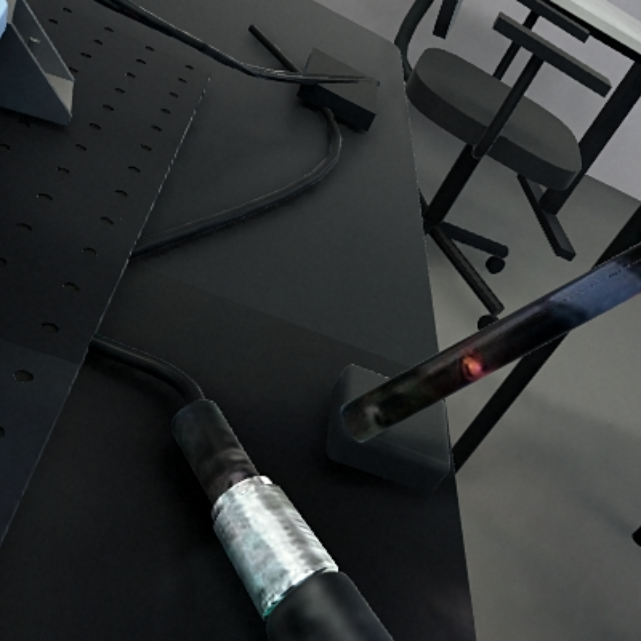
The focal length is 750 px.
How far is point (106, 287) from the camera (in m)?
0.292
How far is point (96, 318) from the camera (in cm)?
27.7
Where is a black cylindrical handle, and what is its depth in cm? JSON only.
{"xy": [298, 595], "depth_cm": 21.2}
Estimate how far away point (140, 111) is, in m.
0.410
